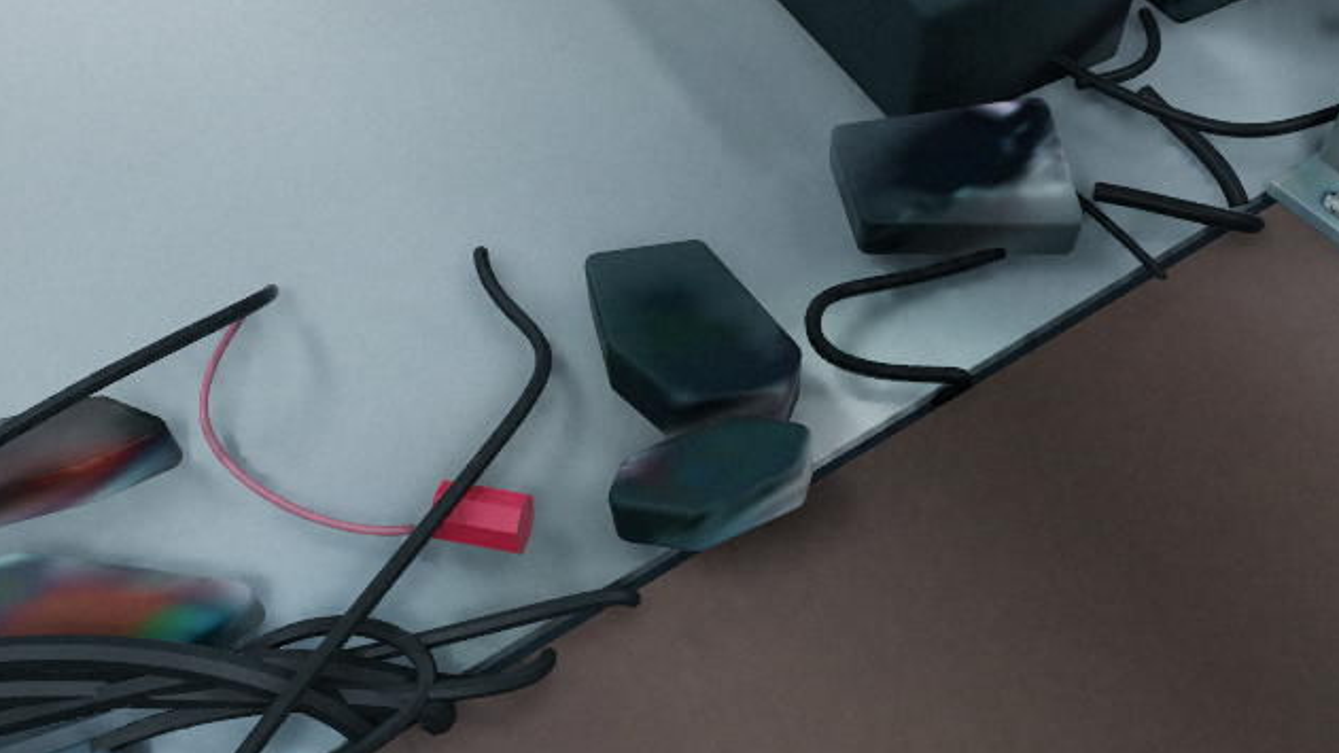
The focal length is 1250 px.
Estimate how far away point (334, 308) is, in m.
0.383
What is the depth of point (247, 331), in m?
0.379
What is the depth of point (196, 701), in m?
0.286
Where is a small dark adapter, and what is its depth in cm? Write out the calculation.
Location: (720, 491)
Opposite edges: (615, 525), (812, 439)
Apparent size = sqrt((812 - 615)^2 + (525 - 439)^2) = 215 px
Actual size ≈ 5.5 cm
Distance from the camera = focal length * actual size / apparent size = 1250 * 5.5 / 215 = 32.0 cm
